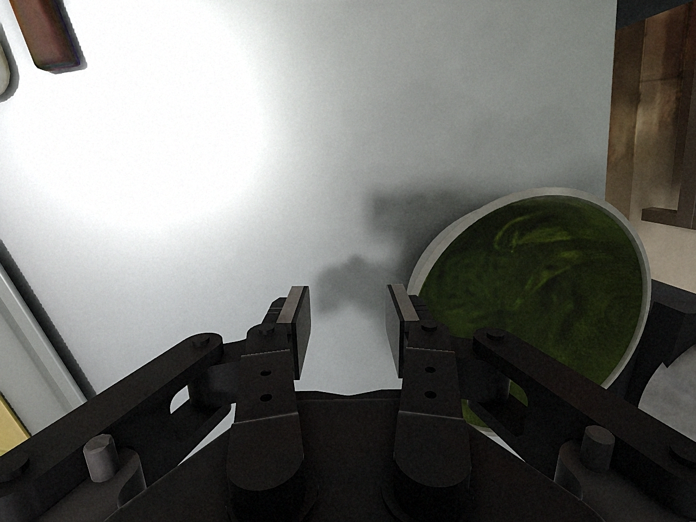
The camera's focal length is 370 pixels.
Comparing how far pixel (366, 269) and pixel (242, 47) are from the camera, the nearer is pixel (242, 47).
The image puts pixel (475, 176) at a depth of 11 inches.
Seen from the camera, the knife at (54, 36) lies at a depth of 8 inches.
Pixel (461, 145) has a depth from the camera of 10 inches.
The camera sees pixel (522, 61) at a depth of 10 inches.
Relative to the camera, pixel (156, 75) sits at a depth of 9 inches.
